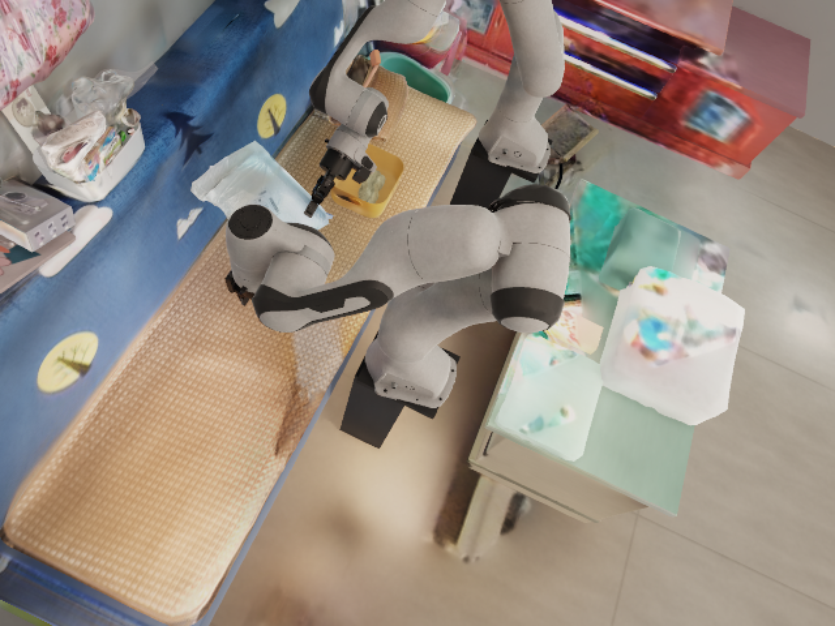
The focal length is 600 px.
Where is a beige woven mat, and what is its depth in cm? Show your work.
Location: (105, 491)
Edge pixels: (109, 378), (275, 482)
Span in pixels = sqrt((275 - 109)^2 + (482 - 378)^2) = 196 px
Real span ≈ 48.0 cm
Depth = focal length * real span / span in pixels = 600 * 48.0 / 196 = 146.9 cm
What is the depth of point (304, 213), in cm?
145.1
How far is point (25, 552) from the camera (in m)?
1.27
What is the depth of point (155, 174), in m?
1.32
